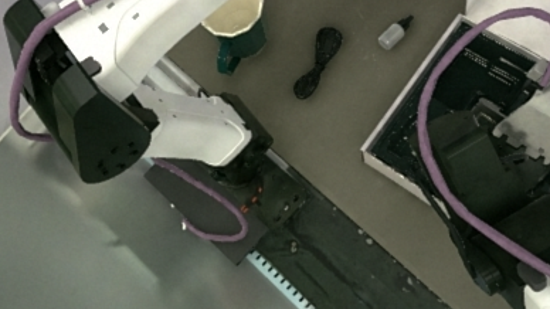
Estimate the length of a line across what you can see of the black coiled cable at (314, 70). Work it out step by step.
True span ≈ 11.4 cm
Edges: (302, 100), (334, 28)
Apparent span = √((334 − 302)² + (100 − 28)²) = 79 px
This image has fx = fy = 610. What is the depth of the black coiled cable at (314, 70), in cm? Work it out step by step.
Distance = focal length × true span / apparent span = 610 × 11.4 / 79 = 88.0 cm
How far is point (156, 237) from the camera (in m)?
0.835
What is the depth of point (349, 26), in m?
0.844
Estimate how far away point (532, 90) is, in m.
0.551
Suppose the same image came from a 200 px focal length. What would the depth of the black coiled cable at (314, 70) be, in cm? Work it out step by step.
Distance = focal length × true span / apparent span = 200 × 11.4 / 79 = 28.9 cm
